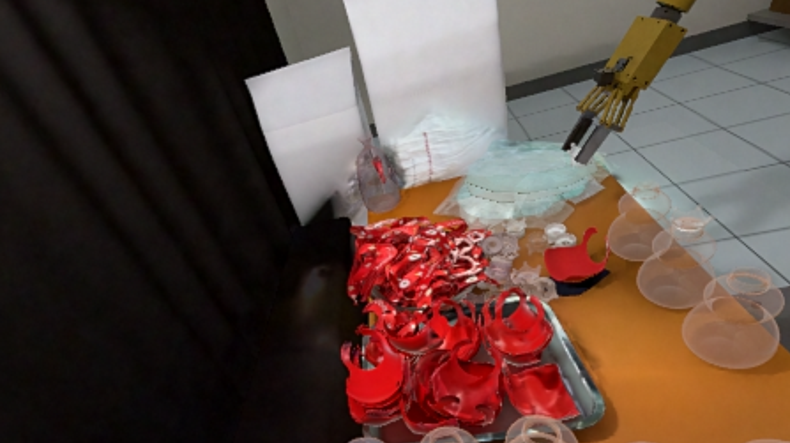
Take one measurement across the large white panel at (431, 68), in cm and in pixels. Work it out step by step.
Real size ~ 34.2 cm
Edge pixels: (366, 86), (501, 51)
Size in the image = sqrt((501 - 366)**2 + (86 - 51)**2) = 139 px
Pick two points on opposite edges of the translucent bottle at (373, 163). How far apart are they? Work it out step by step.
Real size ~ 20.7 cm
Edge pixels: (368, 134), (383, 211)
Size in the image = sqrt((383 - 368)**2 + (211 - 134)**2) = 78 px
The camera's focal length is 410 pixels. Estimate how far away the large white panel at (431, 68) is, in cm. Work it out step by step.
Distance = focal length * real size / size in the image = 410 * 34.2 / 139 = 100.9 cm
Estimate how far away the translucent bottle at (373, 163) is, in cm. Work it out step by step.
Distance = focal length * real size / size in the image = 410 * 20.7 / 78 = 108.8 cm
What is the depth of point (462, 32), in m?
0.997
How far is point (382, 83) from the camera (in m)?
1.066
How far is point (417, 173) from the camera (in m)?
1.184
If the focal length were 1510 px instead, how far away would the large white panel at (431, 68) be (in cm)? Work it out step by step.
Distance = focal length * real size / size in the image = 1510 * 34.2 / 139 = 371.5 cm
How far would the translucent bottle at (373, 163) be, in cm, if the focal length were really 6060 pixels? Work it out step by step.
Distance = focal length * real size / size in the image = 6060 * 20.7 / 78 = 1608.2 cm
